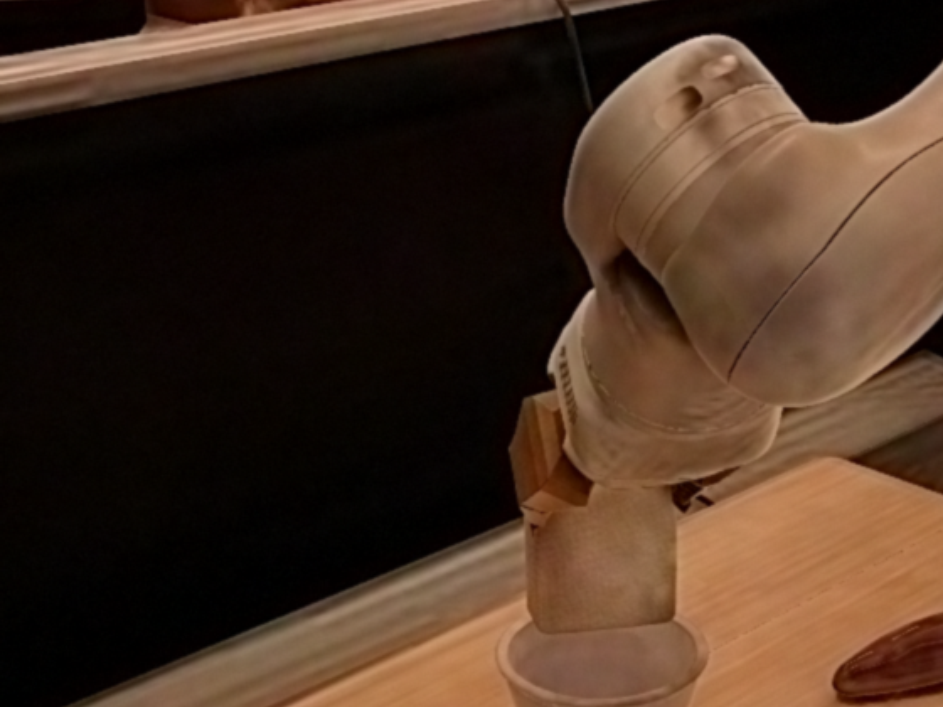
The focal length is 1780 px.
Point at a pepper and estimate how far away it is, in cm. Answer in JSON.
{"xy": [930, 655], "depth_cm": 106.7}
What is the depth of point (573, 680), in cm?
94.4
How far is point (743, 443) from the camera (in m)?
0.719
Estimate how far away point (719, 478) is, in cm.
78.3
